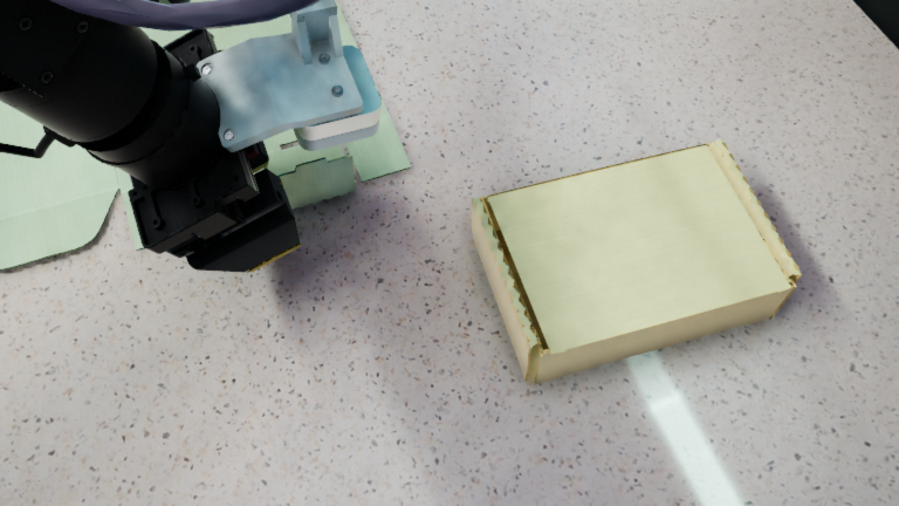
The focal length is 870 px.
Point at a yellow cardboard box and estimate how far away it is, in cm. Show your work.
Location: (567, 275)
Edge pixels: (494, 294), (769, 216)
Span in pixels = sqrt((769 - 494)^2 + (294 - 216)^2) = 286 px
Physical span ≈ 16.1 cm
Distance from the camera = focal length * physical span / span in pixels = 870 * 16.1 / 286 = 49.0 cm
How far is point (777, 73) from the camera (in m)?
0.606
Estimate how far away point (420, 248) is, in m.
0.521
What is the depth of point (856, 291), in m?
0.512
